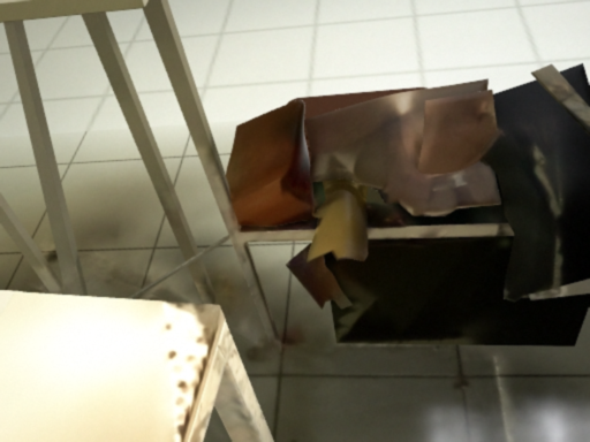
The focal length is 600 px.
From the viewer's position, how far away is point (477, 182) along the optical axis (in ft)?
3.366

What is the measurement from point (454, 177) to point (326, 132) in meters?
0.244

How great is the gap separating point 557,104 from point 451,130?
0.203 meters

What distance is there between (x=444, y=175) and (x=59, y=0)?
659 millimetres

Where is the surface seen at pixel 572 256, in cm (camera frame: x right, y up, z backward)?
(46.1, -5.9, -99.1)

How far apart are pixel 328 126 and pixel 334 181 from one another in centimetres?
10.3

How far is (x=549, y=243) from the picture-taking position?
39.00 inches

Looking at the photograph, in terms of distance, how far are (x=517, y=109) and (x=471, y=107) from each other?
0.310ft

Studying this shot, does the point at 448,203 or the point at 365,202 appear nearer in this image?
the point at 448,203

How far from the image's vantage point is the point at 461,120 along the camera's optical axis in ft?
3.335

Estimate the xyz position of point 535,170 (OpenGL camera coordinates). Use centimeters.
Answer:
(40.7, 8.5, -100.9)

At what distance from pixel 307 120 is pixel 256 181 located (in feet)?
0.630

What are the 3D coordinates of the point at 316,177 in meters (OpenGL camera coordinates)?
(0.039, 0.078, -1.077)

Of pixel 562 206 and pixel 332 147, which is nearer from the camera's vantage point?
pixel 562 206

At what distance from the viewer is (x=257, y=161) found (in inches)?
39.75

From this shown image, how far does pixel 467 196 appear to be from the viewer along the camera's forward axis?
1.011 metres

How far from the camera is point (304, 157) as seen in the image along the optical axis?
3.445ft

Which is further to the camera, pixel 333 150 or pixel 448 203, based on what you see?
pixel 333 150

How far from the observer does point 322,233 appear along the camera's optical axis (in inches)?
41.31

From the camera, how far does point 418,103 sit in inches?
42.37

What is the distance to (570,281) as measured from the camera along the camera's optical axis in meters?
0.991
